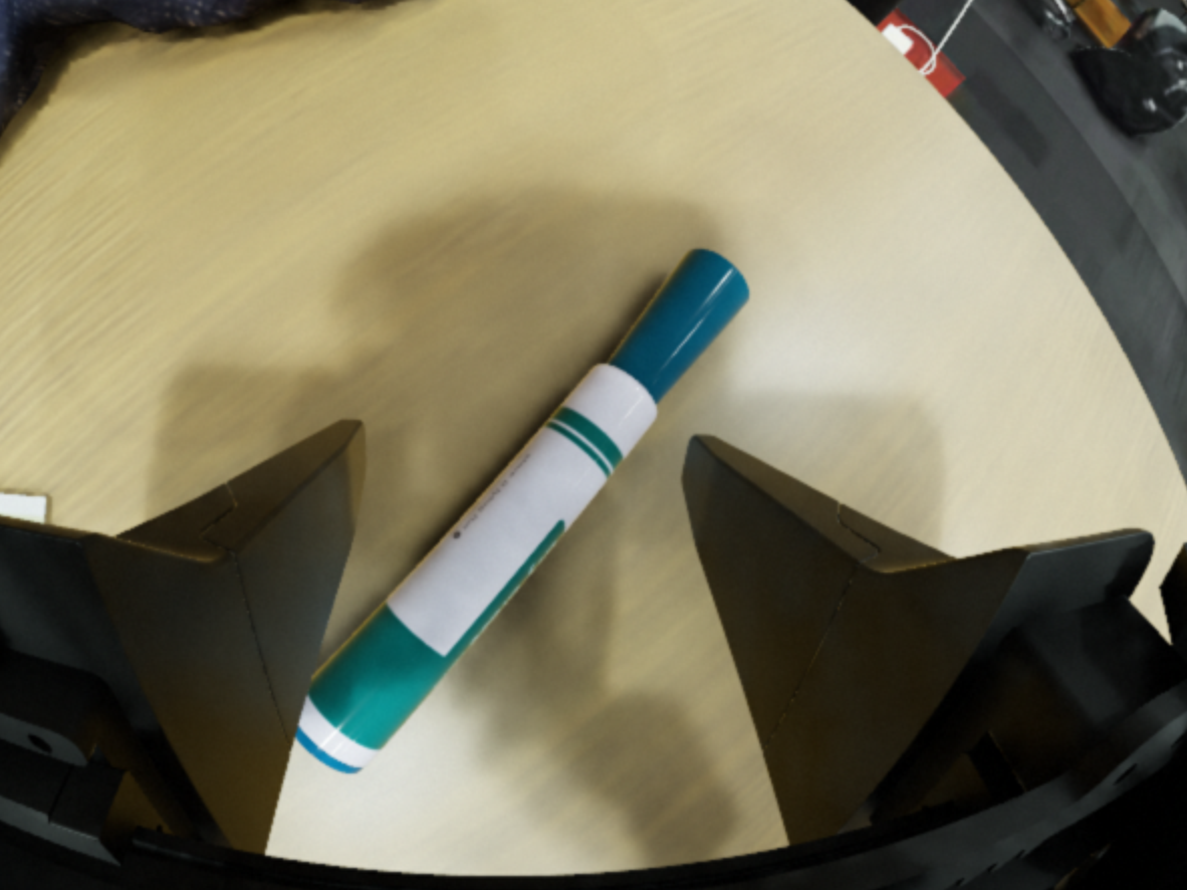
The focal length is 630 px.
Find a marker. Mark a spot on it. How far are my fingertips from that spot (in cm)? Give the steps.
Where the fingertips would meet: at (528, 455), depth ~ 11.3 cm
Marker: at (579, 438), depth ~ 11.8 cm
Forward = object depth - fingertip depth = 11.8 - 11.3 = 0.5 cm
Right of the fingertips ~ 1.0 cm
Down from the fingertips ~ -0.3 cm
Distance = sqrt(forward**2 + right**2 + down**2) = sqrt(0.5**2 + 1.0**2 + (-0.3)**2) = 1.2 cm
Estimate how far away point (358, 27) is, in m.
0.157
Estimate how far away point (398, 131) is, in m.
0.150
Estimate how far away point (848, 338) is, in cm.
14.9
